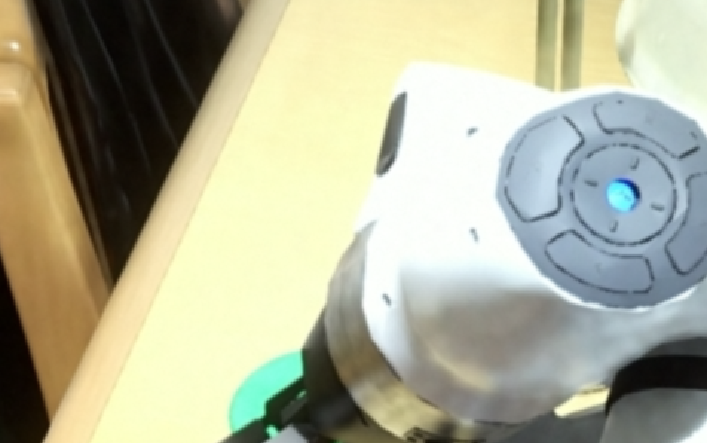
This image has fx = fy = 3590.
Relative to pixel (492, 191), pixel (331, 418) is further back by 0.19 meters.
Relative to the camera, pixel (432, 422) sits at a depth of 1.19 meters.
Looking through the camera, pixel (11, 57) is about 1.70 meters away.
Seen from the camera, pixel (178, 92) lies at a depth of 1.97 meters.
